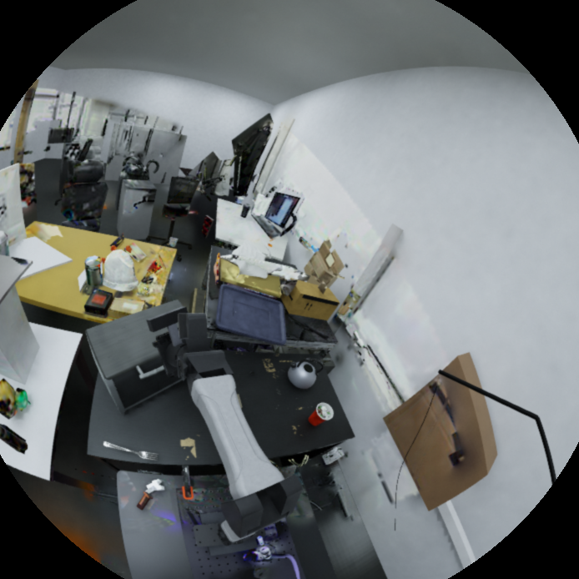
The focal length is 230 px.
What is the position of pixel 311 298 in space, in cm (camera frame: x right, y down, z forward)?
(12.1, 4.8, 123.0)

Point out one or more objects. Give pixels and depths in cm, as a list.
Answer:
- black box (100, 296): 76.4 cm
- blue plastic bin lid (232, 318): 96.8 cm
- dark metal tin (90, 269): 75.7 cm
- white hat (124, 273): 87.4 cm
- silver kettle (299, 378): 93.9 cm

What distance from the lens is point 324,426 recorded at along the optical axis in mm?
840

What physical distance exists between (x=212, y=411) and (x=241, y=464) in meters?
0.083

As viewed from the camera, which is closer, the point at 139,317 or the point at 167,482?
the point at 167,482

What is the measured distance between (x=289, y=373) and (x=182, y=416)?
0.510m

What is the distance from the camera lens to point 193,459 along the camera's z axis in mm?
531

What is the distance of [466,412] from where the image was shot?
61.3 centimetres

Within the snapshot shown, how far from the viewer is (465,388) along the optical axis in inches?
25.72

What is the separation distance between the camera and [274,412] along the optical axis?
31.89 inches

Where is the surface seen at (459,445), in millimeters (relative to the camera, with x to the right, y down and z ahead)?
(703, 634, 586)

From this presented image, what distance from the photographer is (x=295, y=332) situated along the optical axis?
1.160 metres

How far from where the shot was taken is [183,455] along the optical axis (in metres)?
0.524

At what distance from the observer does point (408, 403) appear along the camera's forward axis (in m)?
0.874

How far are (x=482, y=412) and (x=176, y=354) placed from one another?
1134 mm

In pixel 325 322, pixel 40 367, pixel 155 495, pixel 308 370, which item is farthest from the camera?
pixel 325 322

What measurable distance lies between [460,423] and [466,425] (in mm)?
34

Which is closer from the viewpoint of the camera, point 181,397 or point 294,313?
point 181,397
